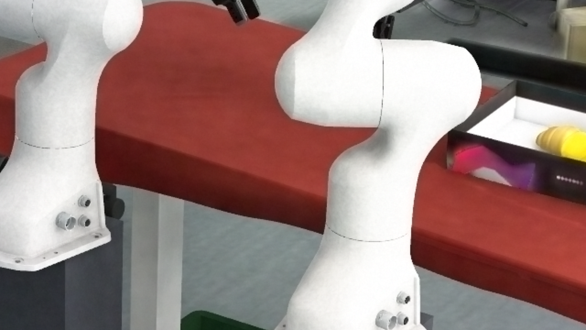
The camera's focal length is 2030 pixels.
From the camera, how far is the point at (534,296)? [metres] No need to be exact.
Judging by eye, the point at (534,296) is 2.9 m from the camera.
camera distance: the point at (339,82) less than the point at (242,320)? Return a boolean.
True
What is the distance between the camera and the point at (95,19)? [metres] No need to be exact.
The z-distance from the camera to the point at (95,19) is 2.7 m.
